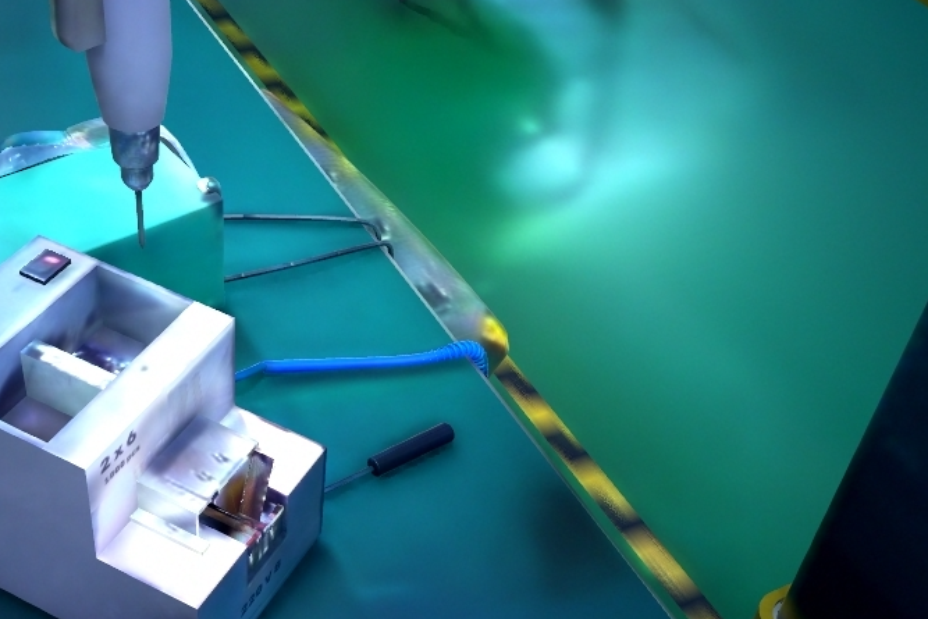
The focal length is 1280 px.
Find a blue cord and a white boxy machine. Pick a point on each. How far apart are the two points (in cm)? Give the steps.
Blue cord: pixel (475, 348), depth: about 87.3 cm
White boxy machine: pixel (88, 440), depth: about 59.3 cm
Gap in the image plane: about 19.8 cm
Depth gap = 87.3 - 59.3 = 28.0 cm
Total distance = sqrt(gap in the image plane^2 + depth gap^2) = sqrt(19.8^2 + 28.0^2) = 34.3 cm
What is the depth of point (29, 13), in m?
1.147
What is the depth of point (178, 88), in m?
1.080
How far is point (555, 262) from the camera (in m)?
2.220
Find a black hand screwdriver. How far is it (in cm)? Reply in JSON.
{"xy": [436, 434], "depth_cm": 79.7}
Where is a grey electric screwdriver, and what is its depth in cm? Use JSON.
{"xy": [117, 6], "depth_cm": 50.9}
